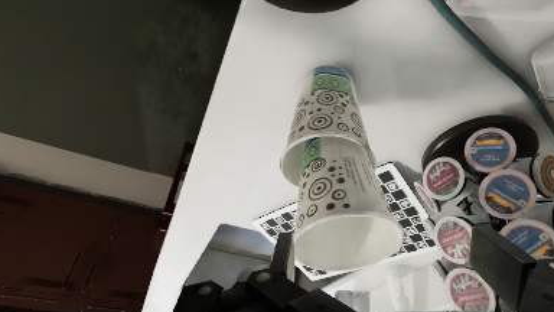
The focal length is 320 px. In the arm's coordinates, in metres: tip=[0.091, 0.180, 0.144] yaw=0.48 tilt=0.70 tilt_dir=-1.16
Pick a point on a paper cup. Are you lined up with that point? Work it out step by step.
Paper cup: pixel (333, 181)
Where the gripper would land if lowered straight down: (354, 15)
Error right in the image ≈ -0.020 m
Error up in the image ≈ -0.045 m
Image right, in the arm's axes = (cos(yaw), sin(yaw)) = (cos(0.48), sin(0.48)) = (0.887, 0.462)
Image up, in the arm's axes = (-sin(yaw), cos(yaw)) = (-0.462, 0.887)
Move = error right × image right + error up × image up = -0.020 × (0.887, 0.462) + (-0.045) × (-0.462, 0.887) = (0.003, -0.049) m
New position = tip + move = (0.091, 0.180) + (0.003, -0.049) = (0.094, 0.131) m
Distance to move = √(0.003² + (-0.049)²) = 0.049 m
Lined up (within 0.02 m)? 0.049 ≥ 0.02, so no
